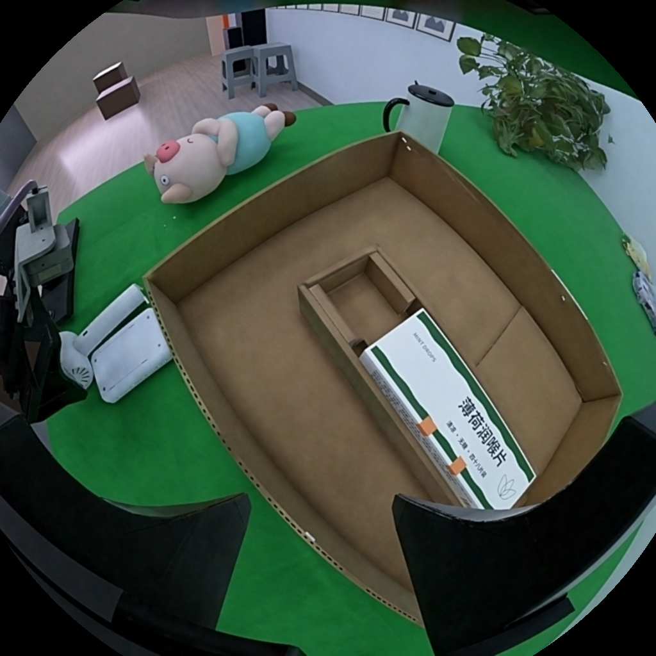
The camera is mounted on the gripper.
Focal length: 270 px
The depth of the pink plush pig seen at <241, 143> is 0.277 m.
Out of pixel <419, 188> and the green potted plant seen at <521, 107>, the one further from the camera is the green potted plant seen at <521, 107>.
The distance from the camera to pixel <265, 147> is 0.308 m.
